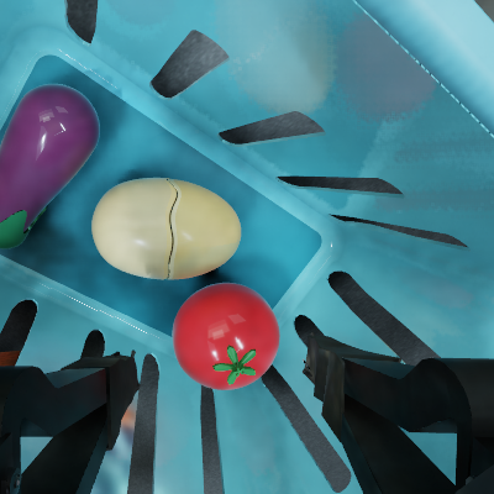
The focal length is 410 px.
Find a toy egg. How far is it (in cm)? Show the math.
Location: (216, 230)
Edges: (203, 274), (204, 187)
Size in the image = √((204 − 203)² + (274 − 187)²) = 87 px
True size ≈ 3.5 cm
Distance from the camera = focal length × true size / size in the image = 410 × 3.5 / 87 = 16.5 cm
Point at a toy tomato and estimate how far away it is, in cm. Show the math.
Location: (209, 346)
Edges: (177, 360), (273, 312)
Size in the image = √((273 − 177)² + (360 − 312)²) = 107 px
True size ≈ 4.9 cm
Distance from the camera = focal length × true size / size in the image = 410 × 4.9 / 107 = 18.8 cm
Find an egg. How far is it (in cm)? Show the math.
Location: (142, 250)
Edges: (128, 272), (136, 179)
Size in the image = √((136 − 128)² + (272 − 179)²) = 93 px
True size ≈ 3.8 cm
Distance from the camera = focal length × true size / size in the image = 410 × 3.8 / 93 = 16.8 cm
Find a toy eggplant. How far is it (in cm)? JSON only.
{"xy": [36, 135], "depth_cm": 14.6}
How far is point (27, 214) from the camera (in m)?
0.17
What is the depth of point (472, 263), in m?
0.14
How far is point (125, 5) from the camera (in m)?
0.11
